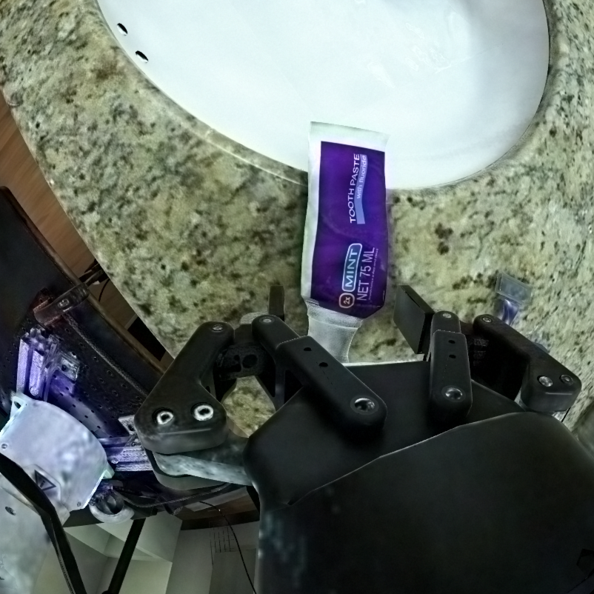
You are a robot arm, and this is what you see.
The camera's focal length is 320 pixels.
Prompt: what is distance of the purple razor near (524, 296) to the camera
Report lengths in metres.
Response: 0.201 m.

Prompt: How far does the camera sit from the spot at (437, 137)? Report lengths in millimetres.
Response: 241 mm.

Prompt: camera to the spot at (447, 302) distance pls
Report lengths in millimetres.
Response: 208 mm.

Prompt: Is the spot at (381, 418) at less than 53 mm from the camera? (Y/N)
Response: N.

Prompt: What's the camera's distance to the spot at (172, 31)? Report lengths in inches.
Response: 7.2 in.

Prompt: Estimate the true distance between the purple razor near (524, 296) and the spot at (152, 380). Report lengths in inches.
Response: 16.3 in.

